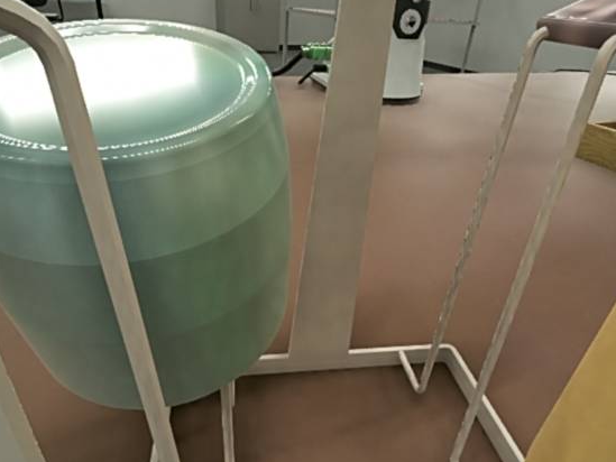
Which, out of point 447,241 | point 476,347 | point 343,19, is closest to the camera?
point 343,19

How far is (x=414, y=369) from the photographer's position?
0.618ft

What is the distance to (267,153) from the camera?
73 mm

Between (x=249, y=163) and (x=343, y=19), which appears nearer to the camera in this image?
(x=249, y=163)

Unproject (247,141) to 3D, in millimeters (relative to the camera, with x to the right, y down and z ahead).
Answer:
(-10, -14, 67)

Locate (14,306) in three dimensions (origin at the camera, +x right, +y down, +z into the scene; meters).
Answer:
(-0.052, 0.013, 0.072)

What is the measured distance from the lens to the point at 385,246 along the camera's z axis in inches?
11.15

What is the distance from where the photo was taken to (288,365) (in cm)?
17.8

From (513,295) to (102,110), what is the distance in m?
0.101

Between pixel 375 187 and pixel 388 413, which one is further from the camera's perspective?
pixel 375 187

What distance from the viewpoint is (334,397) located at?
0.171 m

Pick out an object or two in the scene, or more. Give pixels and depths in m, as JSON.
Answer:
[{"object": "cup rack", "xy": [320, 322], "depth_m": 0.167}]

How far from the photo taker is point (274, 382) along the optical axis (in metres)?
0.176

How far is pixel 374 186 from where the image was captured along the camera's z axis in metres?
0.373

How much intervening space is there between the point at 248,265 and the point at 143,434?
11.2 cm

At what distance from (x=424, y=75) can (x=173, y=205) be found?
40.40 inches

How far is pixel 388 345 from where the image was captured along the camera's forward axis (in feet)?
0.657

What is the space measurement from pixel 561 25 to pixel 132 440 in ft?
0.588
